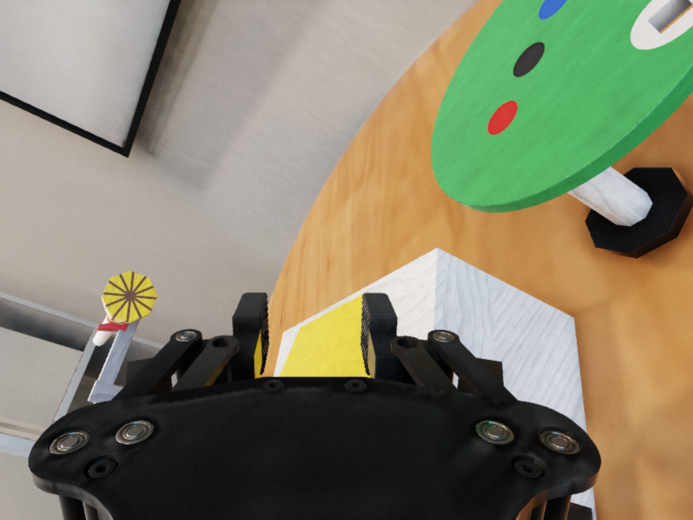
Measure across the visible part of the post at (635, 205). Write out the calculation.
Real span ≈ 3.4 cm
Opposite edges: (620, 174), (657, 247)
Span in the image = √((657 − 620)² + (247 − 174)²) = 82 px
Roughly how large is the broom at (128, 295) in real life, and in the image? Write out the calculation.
Real span ≈ 3.0 cm
Opposite edges: (128, 271), (130, 322)
Span in the image = √((130 − 128)² + (322 − 271)²) = 51 px
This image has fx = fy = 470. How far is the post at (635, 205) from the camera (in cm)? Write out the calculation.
Distance from the camera = focal length × real span ÷ span in the image = 470 × 3.4 ÷ 82 = 19.5 cm
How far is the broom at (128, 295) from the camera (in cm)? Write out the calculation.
Distance from the camera = focal length × real span ÷ span in the image = 470 × 3.0 ÷ 51 = 27.6 cm
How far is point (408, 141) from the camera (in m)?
0.44
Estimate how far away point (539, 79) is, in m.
0.17
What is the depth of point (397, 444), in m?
0.07
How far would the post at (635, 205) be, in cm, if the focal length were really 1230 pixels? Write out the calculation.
Distance from the camera = focal length × real span ÷ span in the image = 1230 × 3.4 ÷ 82 = 51.0 cm
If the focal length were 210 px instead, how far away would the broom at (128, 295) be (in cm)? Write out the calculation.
Distance from the camera = focal length × real span ÷ span in the image = 210 × 3.0 ÷ 51 = 12.4 cm
